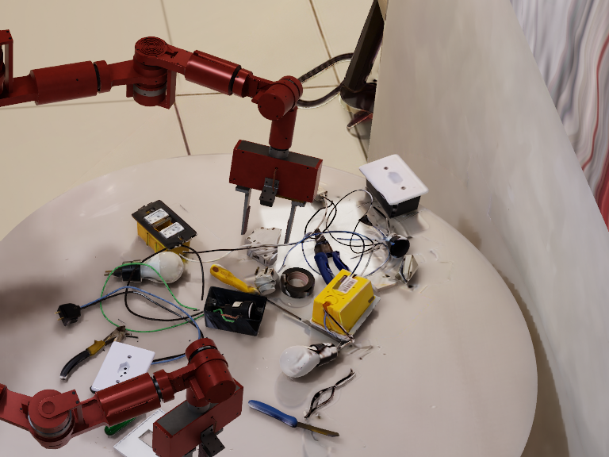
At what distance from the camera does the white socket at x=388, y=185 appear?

15.2 ft.

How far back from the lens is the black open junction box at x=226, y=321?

14.3 ft.

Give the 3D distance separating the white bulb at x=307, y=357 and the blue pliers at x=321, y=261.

0.9 ft.

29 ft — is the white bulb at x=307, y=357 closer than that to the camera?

Yes.

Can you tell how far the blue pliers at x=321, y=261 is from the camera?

14.8 ft.

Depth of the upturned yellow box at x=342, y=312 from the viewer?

14.3 ft.

